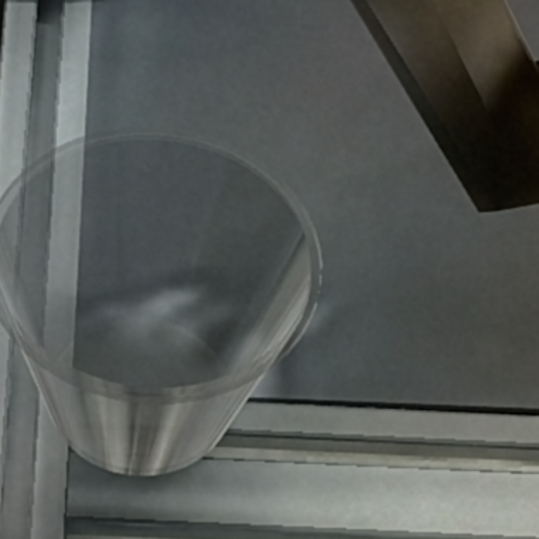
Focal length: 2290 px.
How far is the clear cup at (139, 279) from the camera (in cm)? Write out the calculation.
Actual size ~ 8.9 cm
Endpoints: (43, 400), (243, 151)
Apparent size = sqrt((243 - 43)**2 + (400 - 151)**2) = 319 px
Distance from the camera = focal length * actual size / apparent size = 2290 * 8.9 / 319 = 63.9 cm
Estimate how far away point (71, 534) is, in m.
0.65
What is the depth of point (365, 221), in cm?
71.2
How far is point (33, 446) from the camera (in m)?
0.67
